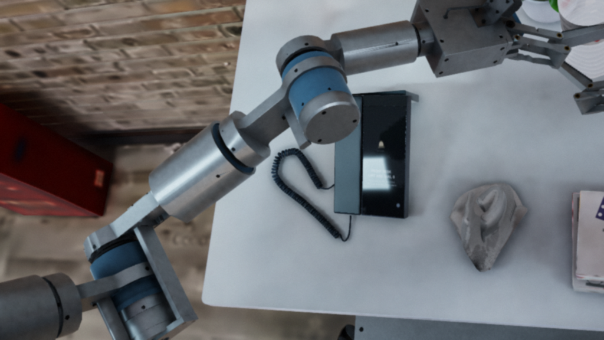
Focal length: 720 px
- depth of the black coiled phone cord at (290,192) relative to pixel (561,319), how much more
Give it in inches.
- about 8.5 in
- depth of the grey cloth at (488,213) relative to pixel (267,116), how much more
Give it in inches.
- about 10.7 in
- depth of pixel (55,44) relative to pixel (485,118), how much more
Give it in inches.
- about 24.0 in
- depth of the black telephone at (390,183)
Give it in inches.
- about 43.7 in
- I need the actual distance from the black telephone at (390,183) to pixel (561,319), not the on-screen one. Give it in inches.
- about 12.3 in
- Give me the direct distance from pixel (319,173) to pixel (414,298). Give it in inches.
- about 10.6 in
